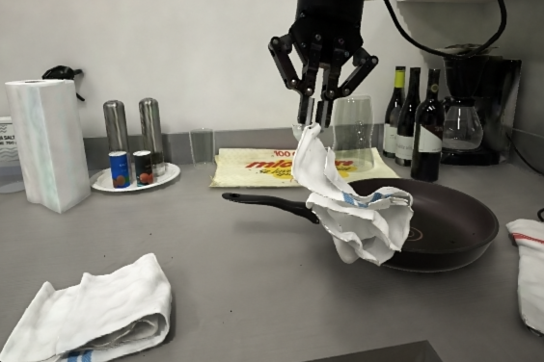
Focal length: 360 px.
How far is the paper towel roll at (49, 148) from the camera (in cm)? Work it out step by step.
Physical size ≈ 29.7 cm
Edge pixels: (38, 79), (60, 212)
Apparent size = √((60 − 38)² + (212 − 79)²) = 135 px
Distance = focal length × physical size ÷ apparent size = 360 × 29.7 ÷ 135 = 79.2 cm
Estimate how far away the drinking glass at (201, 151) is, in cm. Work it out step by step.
Physical size ≈ 12.9 cm
Edge pixels: (201, 128), (201, 169)
Apparent size = 169 − 128 = 41 px
Distance = focal length × physical size ÷ apparent size = 360 × 12.9 ÷ 41 = 113.3 cm
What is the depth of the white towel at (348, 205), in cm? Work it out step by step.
Physical size ≈ 15.1 cm
Edge pixels: (292, 163), (402, 247)
Apparent size = √((402 − 292)² + (247 − 163)²) = 138 px
Distance = focal length × physical size ÷ apparent size = 360 × 15.1 ÷ 138 = 39.4 cm
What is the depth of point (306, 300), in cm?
51.8
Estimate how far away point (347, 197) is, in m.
0.357
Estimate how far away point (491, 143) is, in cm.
112.0
